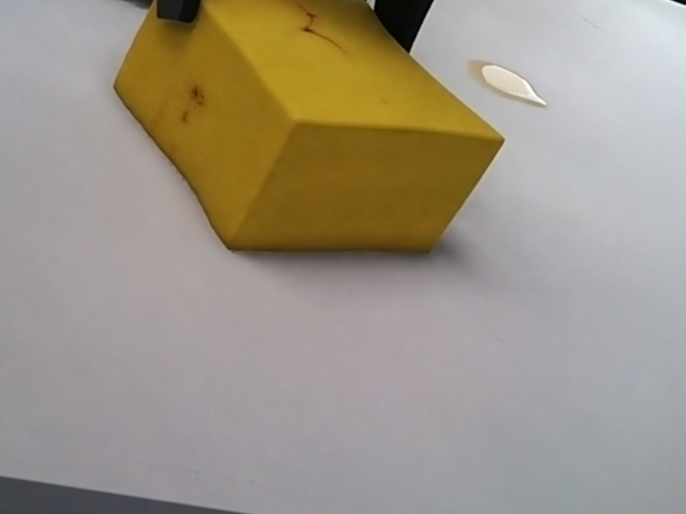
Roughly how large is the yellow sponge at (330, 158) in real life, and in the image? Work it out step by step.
True size ≈ 13.6 cm
Opposite edges: (192, 22), (426, 253)
Size in pixels = √((426 - 192)² + (253 - 22)²) = 329 px
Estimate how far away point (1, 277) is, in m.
0.41
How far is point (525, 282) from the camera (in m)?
0.55
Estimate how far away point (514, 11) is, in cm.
89.7
